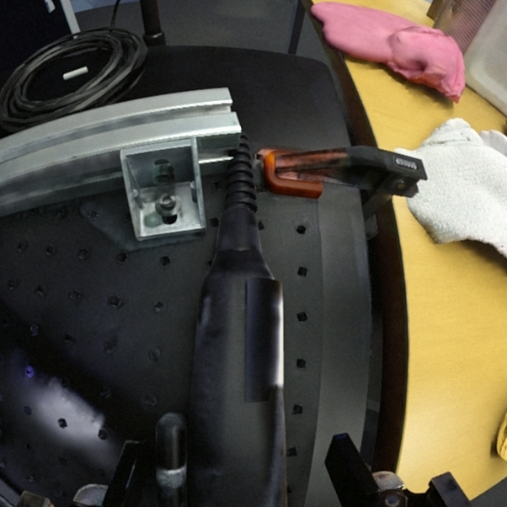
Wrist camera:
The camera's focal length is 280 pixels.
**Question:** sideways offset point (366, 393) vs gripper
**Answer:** Estimate: 82 millimeters right.

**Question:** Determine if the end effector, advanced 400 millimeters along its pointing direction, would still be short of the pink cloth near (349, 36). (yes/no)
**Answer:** No.

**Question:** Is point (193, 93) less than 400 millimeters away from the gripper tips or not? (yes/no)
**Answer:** Yes.

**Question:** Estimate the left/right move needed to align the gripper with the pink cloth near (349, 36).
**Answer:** About 153 millimeters right.

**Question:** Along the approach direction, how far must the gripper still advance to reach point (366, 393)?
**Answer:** Estimated 28 millimeters.

